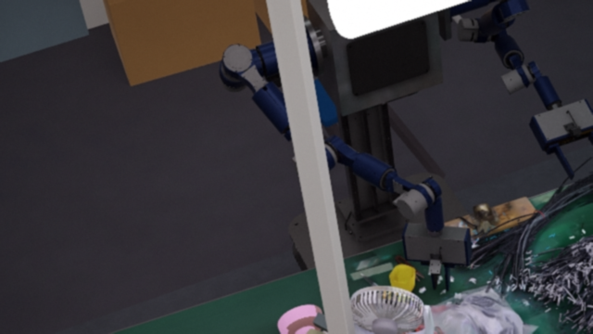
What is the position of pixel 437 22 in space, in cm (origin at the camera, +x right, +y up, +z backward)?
(35.0, 35.6, -324.8)

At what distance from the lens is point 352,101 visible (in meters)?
3.305

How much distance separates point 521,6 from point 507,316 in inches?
31.40

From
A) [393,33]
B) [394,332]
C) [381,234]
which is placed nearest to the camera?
[394,332]

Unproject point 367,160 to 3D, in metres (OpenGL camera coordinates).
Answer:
(0.165, 0.016, -3.057)

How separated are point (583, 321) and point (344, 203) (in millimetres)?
1168

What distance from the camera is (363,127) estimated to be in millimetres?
3731

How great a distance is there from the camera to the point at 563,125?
10.918 feet

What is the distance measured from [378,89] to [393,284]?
0.497m

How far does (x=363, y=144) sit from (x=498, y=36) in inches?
19.53

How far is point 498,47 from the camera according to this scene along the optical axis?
3.564 m

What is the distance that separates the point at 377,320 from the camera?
2.965m

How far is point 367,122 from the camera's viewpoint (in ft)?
12.165

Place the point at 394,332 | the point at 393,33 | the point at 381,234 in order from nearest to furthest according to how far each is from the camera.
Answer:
1. the point at 394,332
2. the point at 393,33
3. the point at 381,234

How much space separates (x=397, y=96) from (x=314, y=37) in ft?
0.961

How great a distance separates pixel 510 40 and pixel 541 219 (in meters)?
0.538

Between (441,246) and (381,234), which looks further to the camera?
(381,234)

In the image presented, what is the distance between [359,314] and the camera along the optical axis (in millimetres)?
2976

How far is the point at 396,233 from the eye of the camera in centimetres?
393.2

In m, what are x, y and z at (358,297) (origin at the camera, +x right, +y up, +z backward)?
(0.139, -0.294, -2.967)

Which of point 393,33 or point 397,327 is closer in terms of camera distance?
point 397,327

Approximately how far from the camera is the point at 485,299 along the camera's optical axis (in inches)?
123.36
